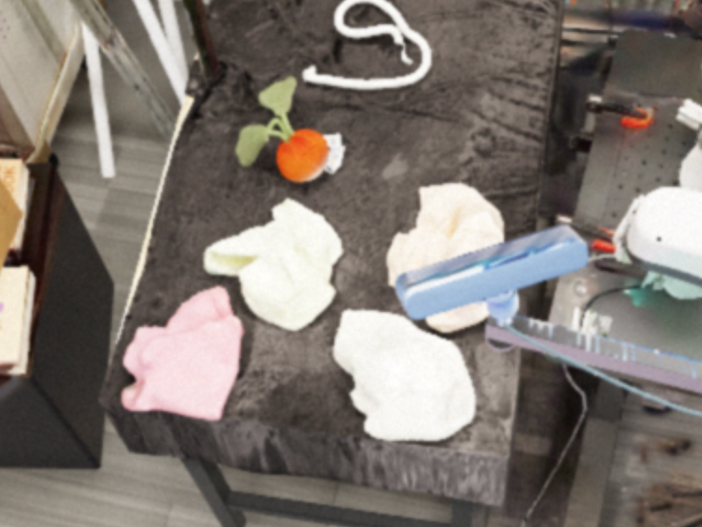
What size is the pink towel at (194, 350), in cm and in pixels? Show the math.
True span ≈ 16.0 cm
Opposite edges: (132, 343), (238, 356)
Span in the image = √((238 − 132)² + (356 − 343)²) = 107 px
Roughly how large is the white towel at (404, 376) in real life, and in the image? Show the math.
True span ≈ 17.7 cm
Opposite edges: (404, 318), (404, 438)
Span in the image = 438 − 318 = 120 px
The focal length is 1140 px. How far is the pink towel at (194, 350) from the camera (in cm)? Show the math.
Distance from the camera = focal length × true span / span in the image = 1140 × 16.0 / 107 = 170.5 cm
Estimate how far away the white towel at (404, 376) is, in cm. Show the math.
Distance from the camera = focal length × true span / span in the image = 1140 × 17.7 / 120 = 168.2 cm
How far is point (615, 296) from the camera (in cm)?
164.6
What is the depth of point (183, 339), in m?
1.624
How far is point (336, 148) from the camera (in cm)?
181.9
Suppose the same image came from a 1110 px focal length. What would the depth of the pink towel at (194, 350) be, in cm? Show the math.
Distance from the camera = focal length × true span / span in the image = 1110 × 16.0 / 107 = 166.0 cm
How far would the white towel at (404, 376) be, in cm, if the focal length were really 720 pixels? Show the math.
Distance from the camera = focal length × true span / span in the image = 720 × 17.7 / 120 = 106.2 cm
